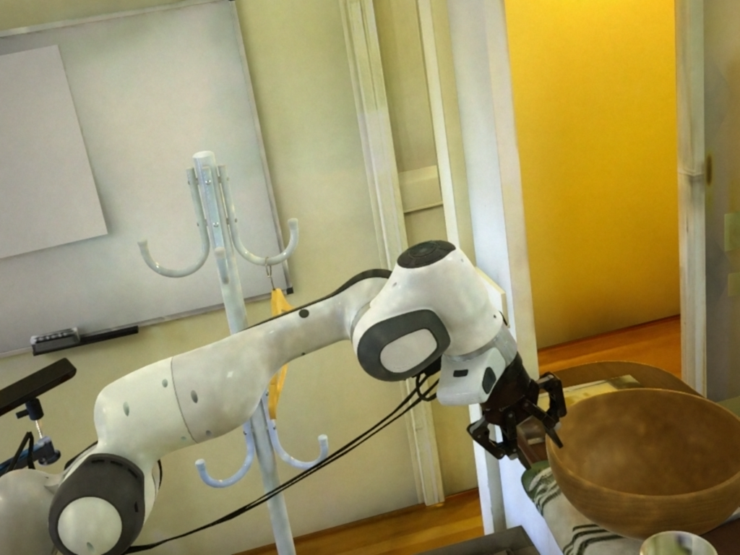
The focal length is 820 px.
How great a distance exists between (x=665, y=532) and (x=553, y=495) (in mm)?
282

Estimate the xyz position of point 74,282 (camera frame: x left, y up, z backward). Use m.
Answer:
(0.897, -0.016, -2.479)

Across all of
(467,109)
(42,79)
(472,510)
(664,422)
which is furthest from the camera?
(472,510)

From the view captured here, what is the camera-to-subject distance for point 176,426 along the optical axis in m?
0.94

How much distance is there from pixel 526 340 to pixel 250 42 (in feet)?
4.36

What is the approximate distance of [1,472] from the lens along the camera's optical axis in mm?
1383

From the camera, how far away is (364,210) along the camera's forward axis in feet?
8.59

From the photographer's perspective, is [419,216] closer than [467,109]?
No

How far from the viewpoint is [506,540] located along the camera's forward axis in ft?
5.75

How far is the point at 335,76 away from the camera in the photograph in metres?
2.46

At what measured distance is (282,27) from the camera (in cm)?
238.5

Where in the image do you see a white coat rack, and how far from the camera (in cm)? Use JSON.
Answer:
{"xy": [235, 311], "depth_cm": 159.3}

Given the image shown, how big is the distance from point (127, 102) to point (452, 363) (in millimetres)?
1672

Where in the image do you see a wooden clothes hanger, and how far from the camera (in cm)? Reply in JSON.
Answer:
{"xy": [273, 391], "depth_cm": 145.9}

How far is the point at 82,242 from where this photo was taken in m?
2.45

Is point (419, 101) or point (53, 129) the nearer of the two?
point (53, 129)

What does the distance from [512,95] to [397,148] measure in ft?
3.96

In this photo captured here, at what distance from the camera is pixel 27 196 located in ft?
7.74

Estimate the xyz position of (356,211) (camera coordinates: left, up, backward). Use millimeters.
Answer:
(43, 212, -2612)
